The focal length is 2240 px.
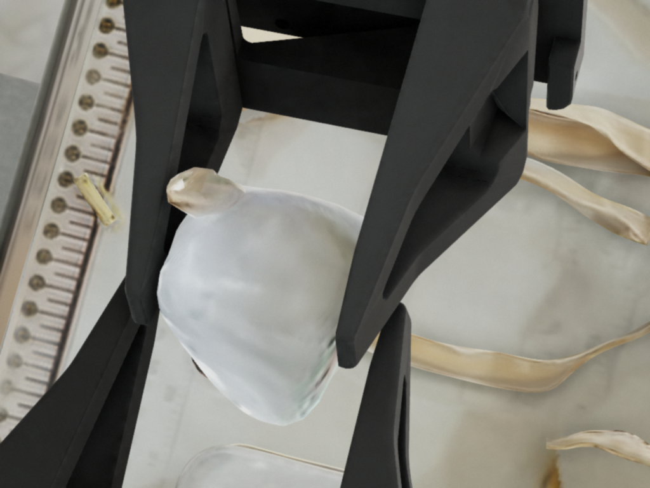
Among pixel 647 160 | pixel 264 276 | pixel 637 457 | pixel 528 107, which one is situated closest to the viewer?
pixel 264 276

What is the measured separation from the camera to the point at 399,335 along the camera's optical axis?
0.477 m

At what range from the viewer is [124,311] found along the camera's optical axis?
0.483 meters

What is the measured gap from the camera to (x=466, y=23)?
45.2 cm

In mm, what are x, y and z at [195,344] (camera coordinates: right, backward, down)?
(-27, -460, 21)

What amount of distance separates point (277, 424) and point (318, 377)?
0.026 metres

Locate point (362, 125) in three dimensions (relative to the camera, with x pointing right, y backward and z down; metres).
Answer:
(0.009, -0.517, -0.027)

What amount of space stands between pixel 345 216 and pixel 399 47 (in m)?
0.061

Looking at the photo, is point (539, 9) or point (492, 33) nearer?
point (492, 33)

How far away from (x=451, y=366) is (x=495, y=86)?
357 millimetres

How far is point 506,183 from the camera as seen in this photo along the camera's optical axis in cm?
49.9

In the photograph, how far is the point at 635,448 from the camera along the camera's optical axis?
0.756 meters

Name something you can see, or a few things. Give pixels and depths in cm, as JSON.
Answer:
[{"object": "looped strap", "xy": [452, 359], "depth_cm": 80.9}, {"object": "small pale yellow block", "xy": [93, 197], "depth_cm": 81.7}]

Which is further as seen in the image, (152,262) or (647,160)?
(647,160)

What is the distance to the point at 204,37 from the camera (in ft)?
1.559

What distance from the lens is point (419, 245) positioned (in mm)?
474

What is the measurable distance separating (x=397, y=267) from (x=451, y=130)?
0.034 meters

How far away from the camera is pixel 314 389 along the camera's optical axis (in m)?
0.461
